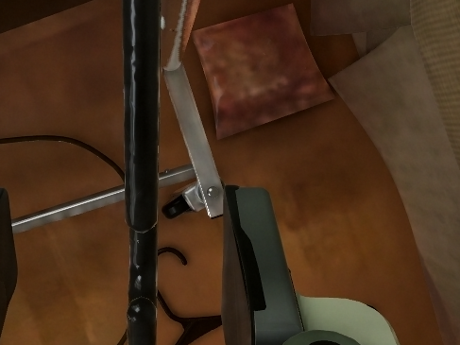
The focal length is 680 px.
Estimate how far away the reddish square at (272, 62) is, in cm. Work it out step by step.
True span ≈ 13.0 cm
Endpoints: (207, 84), (309, 50)
Span in pixels = sqrt((309 - 207)^2 + (84 - 50)^2) = 108 px
Distance from the camera = focal length * true span / span in pixels = 680 * 13.0 / 108 = 81.9 cm
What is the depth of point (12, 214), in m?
0.877
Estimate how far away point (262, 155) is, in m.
0.874
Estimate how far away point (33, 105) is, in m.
0.872
